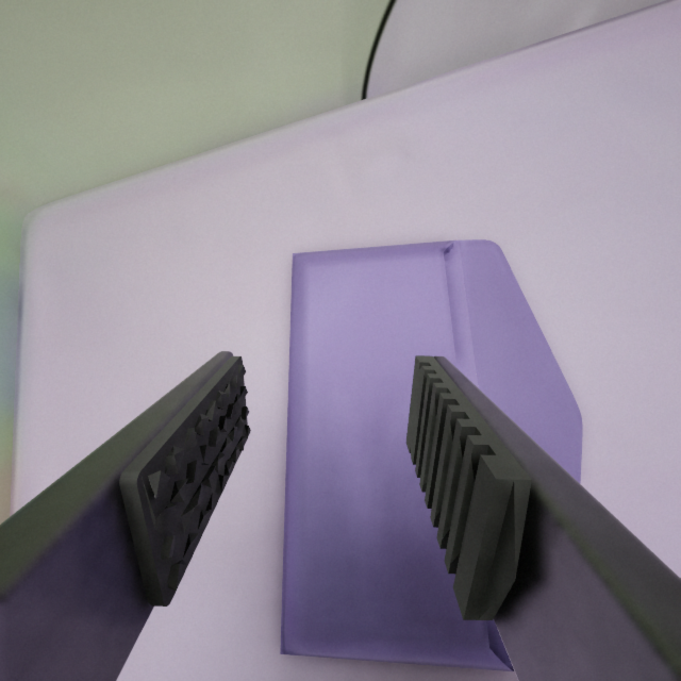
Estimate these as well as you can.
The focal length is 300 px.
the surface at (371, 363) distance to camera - 0.17 m.
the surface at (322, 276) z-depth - 0.19 m.
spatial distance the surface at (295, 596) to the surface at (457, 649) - 0.08 m.
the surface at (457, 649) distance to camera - 0.13 m.
